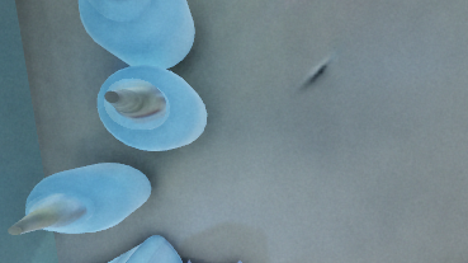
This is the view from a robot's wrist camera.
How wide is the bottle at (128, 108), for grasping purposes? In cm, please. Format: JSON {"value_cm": 3}
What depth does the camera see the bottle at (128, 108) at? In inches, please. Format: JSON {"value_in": 6}
